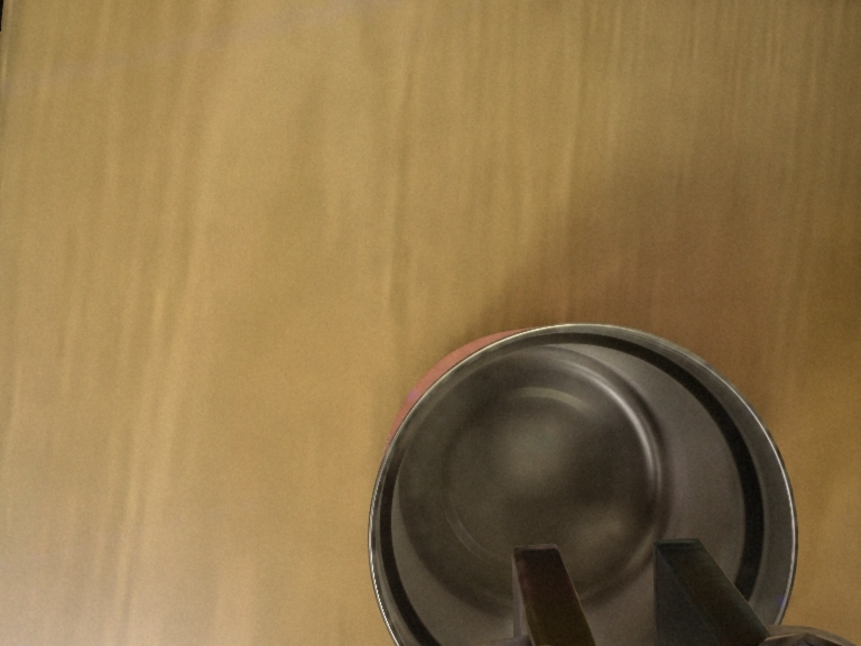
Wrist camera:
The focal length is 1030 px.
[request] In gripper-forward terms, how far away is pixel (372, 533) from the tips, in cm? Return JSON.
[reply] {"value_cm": 3.4}
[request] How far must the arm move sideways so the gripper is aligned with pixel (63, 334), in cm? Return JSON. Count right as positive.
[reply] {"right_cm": -12.9}
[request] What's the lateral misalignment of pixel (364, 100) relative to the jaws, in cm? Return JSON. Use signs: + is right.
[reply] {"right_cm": -4.3}
